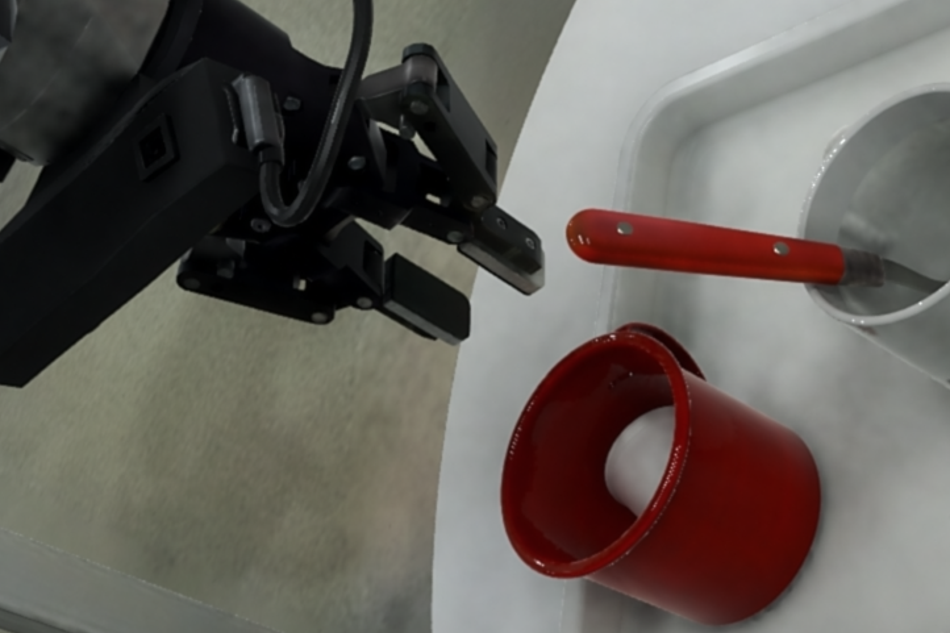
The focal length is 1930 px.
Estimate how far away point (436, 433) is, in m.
2.221
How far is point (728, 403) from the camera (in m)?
0.678
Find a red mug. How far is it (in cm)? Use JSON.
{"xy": [679, 557], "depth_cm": 65.8}
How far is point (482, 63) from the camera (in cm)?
247.0
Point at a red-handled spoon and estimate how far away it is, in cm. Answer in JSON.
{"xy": [719, 250], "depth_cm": 58.6}
